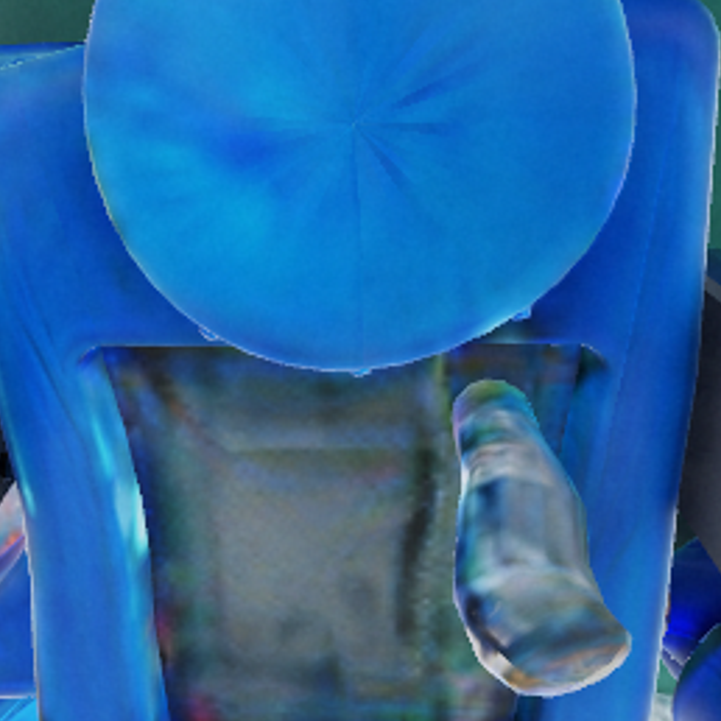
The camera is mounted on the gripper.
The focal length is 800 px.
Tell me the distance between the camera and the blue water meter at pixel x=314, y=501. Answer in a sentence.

The z-distance from the camera to the blue water meter at pixel x=314, y=501 is 91 millimetres.

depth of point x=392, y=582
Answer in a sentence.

Point x=392, y=582 has a depth from the camera of 95 millimetres.

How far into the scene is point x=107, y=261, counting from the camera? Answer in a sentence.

Point x=107, y=261 appears at a camera distance of 71 millimetres.

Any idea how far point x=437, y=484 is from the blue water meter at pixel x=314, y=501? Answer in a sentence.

The direct distance between point x=437, y=484 and the blue water meter at pixel x=314, y=501 works out to 14 millimetres.

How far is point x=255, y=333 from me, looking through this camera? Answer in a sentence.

The depth of point x=255, y=333 is 62 millimetres.

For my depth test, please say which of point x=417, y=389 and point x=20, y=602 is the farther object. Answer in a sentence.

When point x=417, y=389 and point x=20, y=602 are compared by camera distance, the farther is point x=20, y=602.

